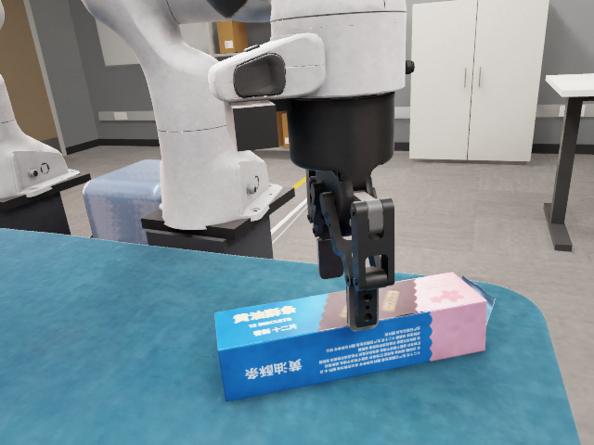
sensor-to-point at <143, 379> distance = 385mm.
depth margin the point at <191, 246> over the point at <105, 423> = 339mm.
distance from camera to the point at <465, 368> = 371mm.
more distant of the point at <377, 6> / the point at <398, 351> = The point at <398, 351>.
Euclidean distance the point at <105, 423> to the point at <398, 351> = 229mm.
